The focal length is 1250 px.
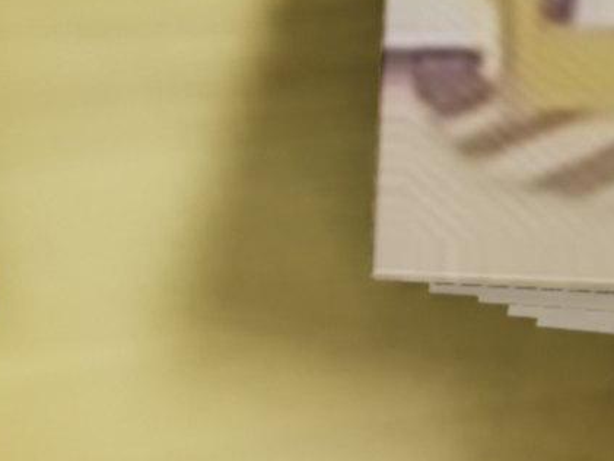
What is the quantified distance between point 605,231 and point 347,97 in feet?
0.319

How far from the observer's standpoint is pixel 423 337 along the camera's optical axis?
0.251 meters

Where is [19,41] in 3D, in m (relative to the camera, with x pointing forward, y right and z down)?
(0.237, -0.054, -0.036)

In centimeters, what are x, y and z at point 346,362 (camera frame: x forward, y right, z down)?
(24.6, 0.8, 2.6)

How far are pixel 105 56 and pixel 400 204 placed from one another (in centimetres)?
9.4

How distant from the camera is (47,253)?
23.3 cm

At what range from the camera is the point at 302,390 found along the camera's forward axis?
243mm

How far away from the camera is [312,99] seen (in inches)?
9.89

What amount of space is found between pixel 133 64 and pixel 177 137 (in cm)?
1.6

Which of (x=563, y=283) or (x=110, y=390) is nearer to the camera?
(x=563, y=283)

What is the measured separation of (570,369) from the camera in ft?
0.850

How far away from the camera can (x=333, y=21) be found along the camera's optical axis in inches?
10.01

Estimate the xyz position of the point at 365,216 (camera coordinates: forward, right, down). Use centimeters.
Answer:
(25.1, 1.2, -0.3)

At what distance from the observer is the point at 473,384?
253 millimetres

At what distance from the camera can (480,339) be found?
255mm

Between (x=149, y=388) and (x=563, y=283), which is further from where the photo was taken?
(x=149, y=388)

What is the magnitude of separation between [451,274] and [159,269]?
90 millimetres

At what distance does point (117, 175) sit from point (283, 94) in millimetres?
37

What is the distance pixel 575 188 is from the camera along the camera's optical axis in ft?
0.555
